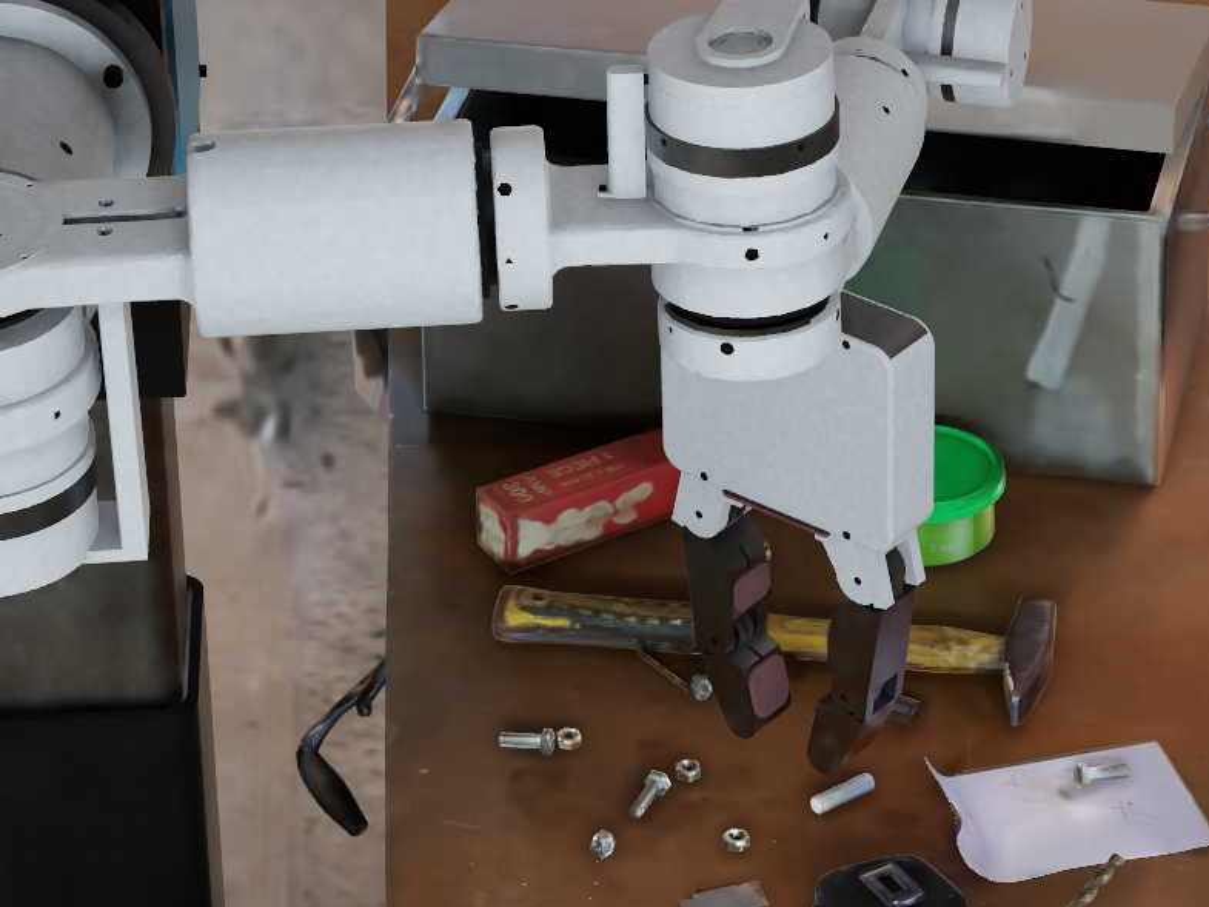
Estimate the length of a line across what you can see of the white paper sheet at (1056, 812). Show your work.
Actual span ≈ 13.9 cm
Opposite edges: (954, 820), (1196, 802)
Span in pixels = √((1196 − 954)² + (820 − 802)²) = 243 px
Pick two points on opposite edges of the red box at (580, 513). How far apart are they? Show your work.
Actual span ≈ 5.4 cm
Opposite edges: (562, 459), (592, 545)
Span in pixels = √((592 − 562)² + (545 − 459)²) = 91 px
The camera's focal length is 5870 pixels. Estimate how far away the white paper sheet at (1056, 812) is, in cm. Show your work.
Depth = focal length × actual span ÷ span in pixels = 5870 × 13.9 ÷ 243 = 335.8 cm
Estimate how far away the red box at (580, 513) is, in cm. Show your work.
Depth = focal length × actual span ÷ span in pixels = 5870 × 5.4 ÷ 91 = 348.3 cm
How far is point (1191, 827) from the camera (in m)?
3.23
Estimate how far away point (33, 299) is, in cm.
263.6
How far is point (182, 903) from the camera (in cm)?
328.7
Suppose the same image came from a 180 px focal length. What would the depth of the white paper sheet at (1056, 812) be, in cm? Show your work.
Depth = focal length × actual span ÷ span in pixels = 180 × 13.9 ÷ 243 = 10.3 cm
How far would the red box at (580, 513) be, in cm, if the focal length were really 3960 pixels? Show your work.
Depth = focal length × actual span ÷ span in pixels = 3960 × 5.4 ÷ 91 = 235.0 cm
